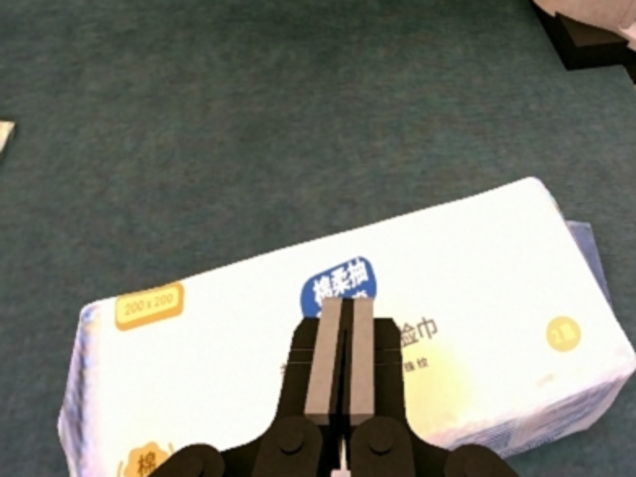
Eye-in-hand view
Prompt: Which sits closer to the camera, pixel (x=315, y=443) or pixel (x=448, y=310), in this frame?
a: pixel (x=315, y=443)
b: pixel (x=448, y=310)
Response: a: pixel (x=315, y=443)

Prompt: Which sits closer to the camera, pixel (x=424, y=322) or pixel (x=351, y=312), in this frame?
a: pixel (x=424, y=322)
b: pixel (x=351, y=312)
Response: b: pixel (x=351, y=312)

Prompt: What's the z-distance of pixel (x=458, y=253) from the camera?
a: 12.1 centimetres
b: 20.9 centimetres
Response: b: 20.9 centimetres

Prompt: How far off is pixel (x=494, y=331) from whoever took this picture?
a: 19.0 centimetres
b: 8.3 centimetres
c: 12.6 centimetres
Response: a: 19.0 centimetres

